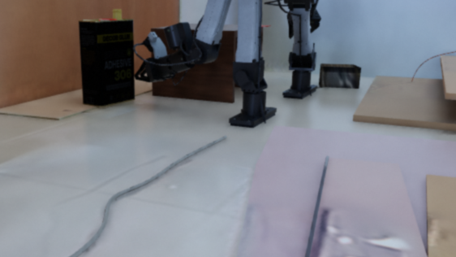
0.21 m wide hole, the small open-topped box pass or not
yes
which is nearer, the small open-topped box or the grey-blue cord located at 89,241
the grey-blue cord
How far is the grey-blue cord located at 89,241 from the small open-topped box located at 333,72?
1.51 m
